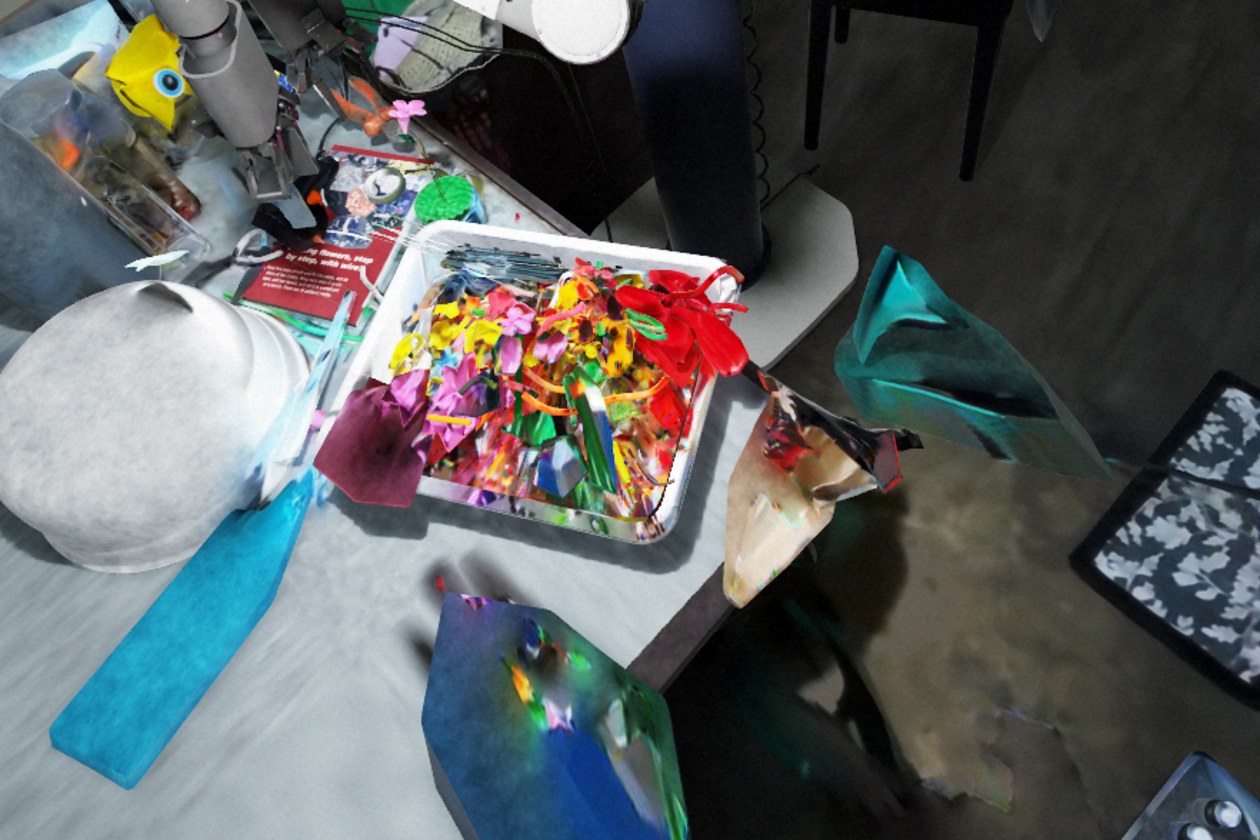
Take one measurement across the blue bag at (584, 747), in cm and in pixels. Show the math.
True span ~ 20.8 cm
Edges: (427, 747), (675, 747)
Span in pixels = 675 - 427 = 248 px
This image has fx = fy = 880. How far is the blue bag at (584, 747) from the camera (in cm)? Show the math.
Depth = focal length * true span / span in pixels = 880 * 20.8 / 248 = 73.8 cm
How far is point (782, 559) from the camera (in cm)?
82.0
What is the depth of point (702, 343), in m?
0.841
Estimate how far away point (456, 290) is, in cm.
98.1
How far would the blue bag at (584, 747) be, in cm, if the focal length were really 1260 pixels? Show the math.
Depth = focal length * true span / span in pixels = 1260 * 20.8 / 248 = 105.7 cm
